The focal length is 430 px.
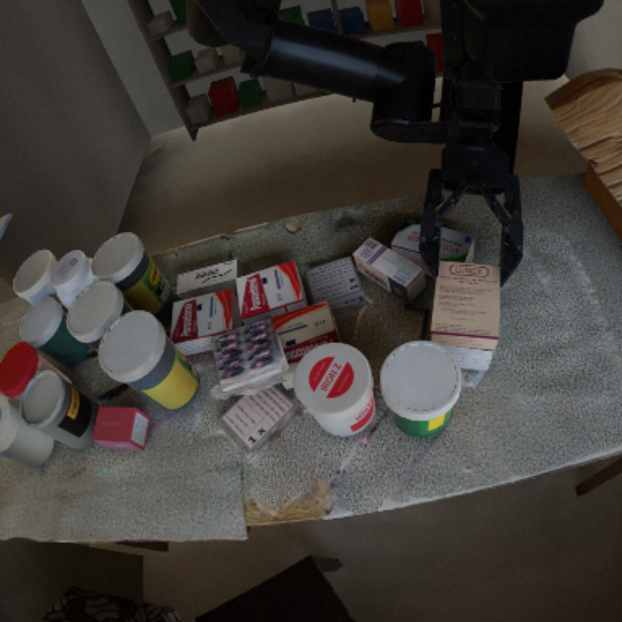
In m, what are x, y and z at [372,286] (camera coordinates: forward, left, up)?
(0.604, -0.087, 0.034)

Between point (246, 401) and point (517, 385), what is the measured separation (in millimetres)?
338

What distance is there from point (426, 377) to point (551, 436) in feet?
0.60

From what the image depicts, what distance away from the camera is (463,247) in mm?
548

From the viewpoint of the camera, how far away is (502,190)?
0.48m

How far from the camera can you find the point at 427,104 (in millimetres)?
478

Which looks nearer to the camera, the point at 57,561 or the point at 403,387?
the point at 403,387

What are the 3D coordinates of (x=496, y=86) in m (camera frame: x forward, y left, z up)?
(0.348, -0.172, 0.215)

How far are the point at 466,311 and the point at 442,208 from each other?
0.12 meters

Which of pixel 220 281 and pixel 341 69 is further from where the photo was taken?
pixel 220 281

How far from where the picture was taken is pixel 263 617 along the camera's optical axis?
2.982 ft

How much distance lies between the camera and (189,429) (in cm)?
54.6

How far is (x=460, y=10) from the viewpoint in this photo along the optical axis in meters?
0.65

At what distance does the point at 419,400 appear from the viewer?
399 millimetres

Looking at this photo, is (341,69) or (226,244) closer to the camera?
(341,69)

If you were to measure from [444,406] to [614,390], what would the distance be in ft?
0.82

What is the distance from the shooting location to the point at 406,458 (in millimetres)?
462
